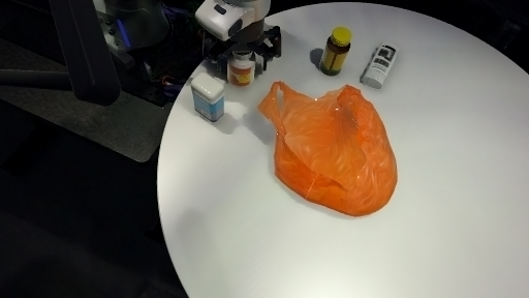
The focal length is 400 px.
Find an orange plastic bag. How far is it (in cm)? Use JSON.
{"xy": [362, 161], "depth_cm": 79.0}
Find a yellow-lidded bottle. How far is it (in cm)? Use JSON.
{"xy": [329, 65], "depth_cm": 85.4}
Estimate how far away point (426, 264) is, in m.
0.706
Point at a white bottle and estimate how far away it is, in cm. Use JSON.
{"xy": [236, 72], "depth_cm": 80.3}
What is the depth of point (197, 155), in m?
0.766
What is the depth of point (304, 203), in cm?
73.9
